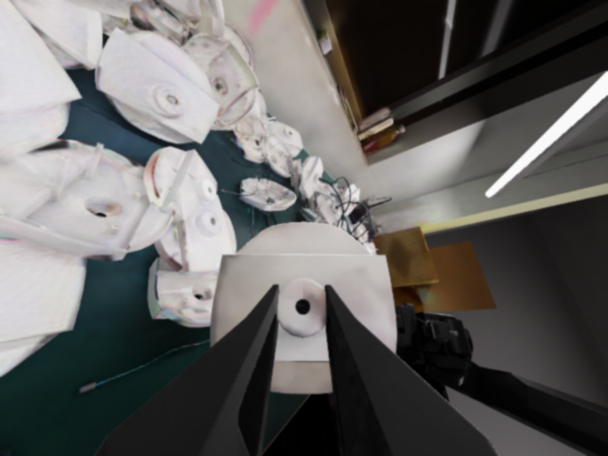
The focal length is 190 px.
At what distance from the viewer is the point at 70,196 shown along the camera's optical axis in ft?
0.52

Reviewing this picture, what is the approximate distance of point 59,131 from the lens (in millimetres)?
159

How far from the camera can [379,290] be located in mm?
116

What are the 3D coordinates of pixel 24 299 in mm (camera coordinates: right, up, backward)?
(-166, -43, -114)

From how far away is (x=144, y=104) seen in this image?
0.21 m

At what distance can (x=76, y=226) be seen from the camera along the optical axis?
14.8 cm

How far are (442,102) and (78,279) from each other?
1.10 meters

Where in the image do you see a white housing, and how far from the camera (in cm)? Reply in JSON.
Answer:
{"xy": [161, 168], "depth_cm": 20.5}

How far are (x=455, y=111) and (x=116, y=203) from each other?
1.11 m

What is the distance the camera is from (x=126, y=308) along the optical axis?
0.18 metres

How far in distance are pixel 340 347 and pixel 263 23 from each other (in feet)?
1.80

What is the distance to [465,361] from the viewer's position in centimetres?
43.2

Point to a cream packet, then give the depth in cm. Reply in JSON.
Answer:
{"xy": [365, 135], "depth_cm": 81.3}

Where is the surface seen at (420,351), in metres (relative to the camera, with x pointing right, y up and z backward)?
(0.209, -0.221, -0.345)

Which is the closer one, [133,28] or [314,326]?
[314,326]

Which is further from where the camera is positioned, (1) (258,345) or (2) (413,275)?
(2) (413,275)

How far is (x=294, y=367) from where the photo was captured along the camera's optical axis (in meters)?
0.11

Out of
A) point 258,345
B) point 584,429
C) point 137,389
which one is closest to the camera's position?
point 258,345

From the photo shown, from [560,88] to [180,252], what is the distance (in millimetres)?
1213
